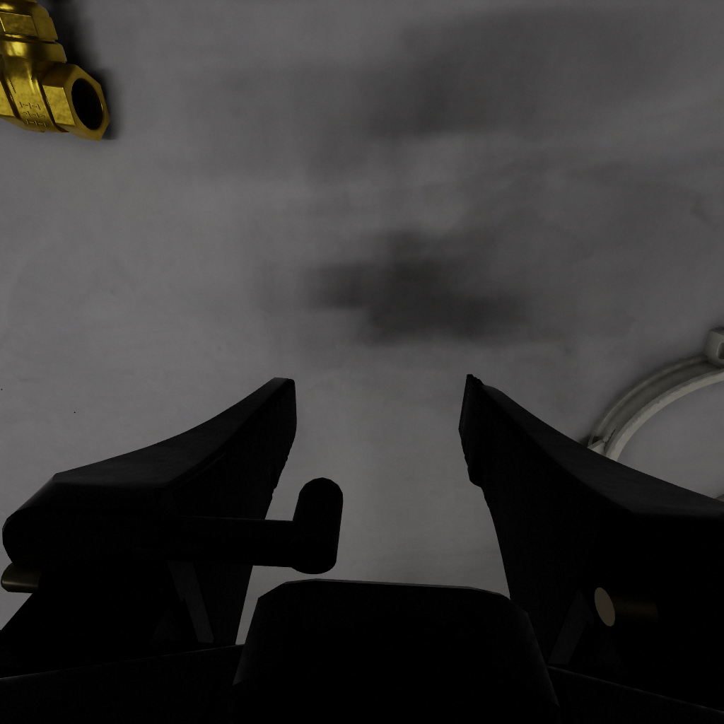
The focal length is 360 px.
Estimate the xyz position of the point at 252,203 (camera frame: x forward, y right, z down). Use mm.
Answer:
(171, -52, -76)

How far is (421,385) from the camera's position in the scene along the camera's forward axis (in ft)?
0.685

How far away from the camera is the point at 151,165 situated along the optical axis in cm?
16.5

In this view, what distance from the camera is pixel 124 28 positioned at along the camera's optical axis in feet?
0.475

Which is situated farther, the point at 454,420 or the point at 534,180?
the point at 454,420

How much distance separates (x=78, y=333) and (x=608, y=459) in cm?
24.9

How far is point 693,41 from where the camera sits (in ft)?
0.462

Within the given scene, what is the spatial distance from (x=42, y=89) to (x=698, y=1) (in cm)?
25.1

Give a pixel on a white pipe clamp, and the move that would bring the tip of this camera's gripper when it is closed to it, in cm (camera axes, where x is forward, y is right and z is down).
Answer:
[680,377], offset (6.9, 16.3, -0.6)

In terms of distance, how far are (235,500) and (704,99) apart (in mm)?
229

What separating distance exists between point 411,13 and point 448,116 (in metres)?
0.038

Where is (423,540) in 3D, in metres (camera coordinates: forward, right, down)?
(0.262, 0.045, 0.131)

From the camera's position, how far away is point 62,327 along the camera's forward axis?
7.91 inches

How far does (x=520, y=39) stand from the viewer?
0.467 ft

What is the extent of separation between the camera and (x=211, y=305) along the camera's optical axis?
19.2 cm

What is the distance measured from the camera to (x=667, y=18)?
138 mm

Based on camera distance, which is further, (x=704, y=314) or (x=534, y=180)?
(x=704, y=314)

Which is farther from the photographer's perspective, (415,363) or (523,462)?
(415,363)
